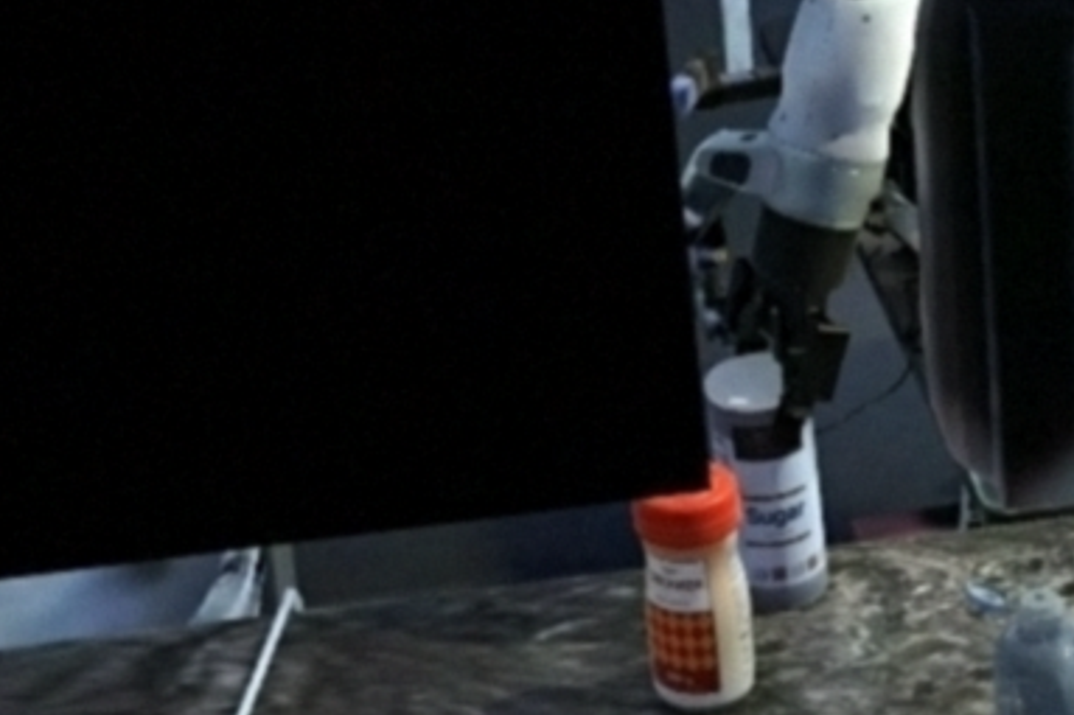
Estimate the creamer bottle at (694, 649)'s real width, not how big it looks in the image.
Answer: 7 cm
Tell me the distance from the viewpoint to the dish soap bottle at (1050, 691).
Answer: 170 cm
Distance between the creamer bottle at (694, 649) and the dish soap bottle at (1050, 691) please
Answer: 41 cm
